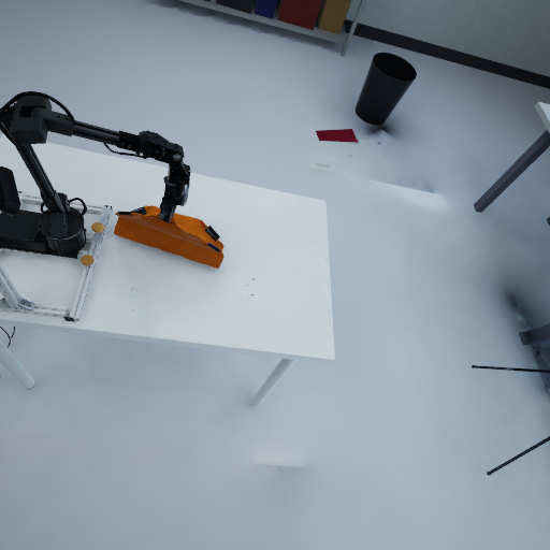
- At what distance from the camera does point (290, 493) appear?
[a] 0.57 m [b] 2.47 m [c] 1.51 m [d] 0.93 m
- c
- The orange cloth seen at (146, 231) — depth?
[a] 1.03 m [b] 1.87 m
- a
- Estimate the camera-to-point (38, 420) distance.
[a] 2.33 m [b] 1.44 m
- b
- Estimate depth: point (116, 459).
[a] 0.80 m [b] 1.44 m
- b
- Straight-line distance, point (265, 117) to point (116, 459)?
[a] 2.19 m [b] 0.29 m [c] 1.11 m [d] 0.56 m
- a
